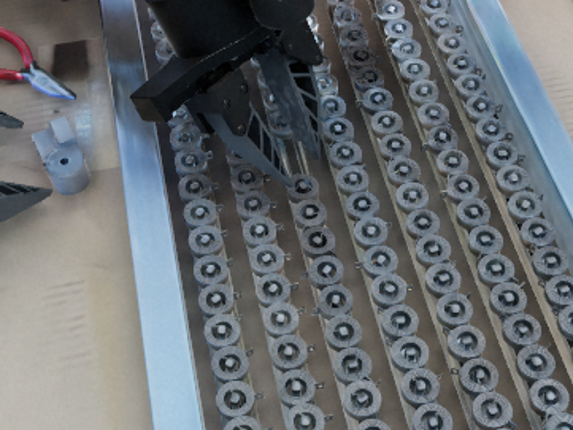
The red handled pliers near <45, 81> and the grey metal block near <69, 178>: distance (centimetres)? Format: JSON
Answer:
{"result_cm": 10.6}
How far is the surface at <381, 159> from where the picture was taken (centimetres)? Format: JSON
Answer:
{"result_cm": 55.6}
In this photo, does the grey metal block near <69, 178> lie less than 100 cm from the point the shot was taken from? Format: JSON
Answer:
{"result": true}
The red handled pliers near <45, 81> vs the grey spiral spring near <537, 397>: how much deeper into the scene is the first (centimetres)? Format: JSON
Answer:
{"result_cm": 17.3}
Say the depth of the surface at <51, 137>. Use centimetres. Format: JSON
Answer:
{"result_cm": 56.8}
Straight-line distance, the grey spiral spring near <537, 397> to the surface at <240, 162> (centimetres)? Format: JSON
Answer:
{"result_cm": 24.0}
